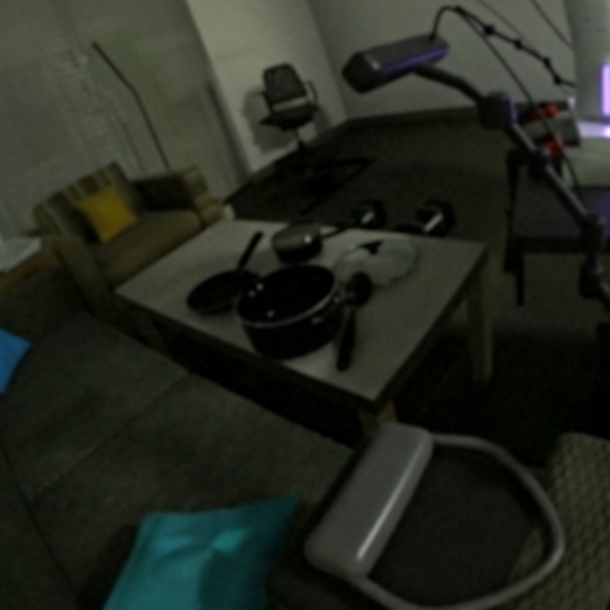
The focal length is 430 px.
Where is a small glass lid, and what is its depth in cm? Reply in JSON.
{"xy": [299, 231], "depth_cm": 125.9}
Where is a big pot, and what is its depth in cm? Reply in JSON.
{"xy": [293, 306], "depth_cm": 103.4}
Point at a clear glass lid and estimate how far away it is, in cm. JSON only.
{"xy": [397, 256], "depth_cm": 101.8}
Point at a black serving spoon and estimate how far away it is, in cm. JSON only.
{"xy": [357, 287], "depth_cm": 98.3}
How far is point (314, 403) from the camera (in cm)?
112.0
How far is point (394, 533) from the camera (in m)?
0.332
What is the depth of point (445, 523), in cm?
32.0
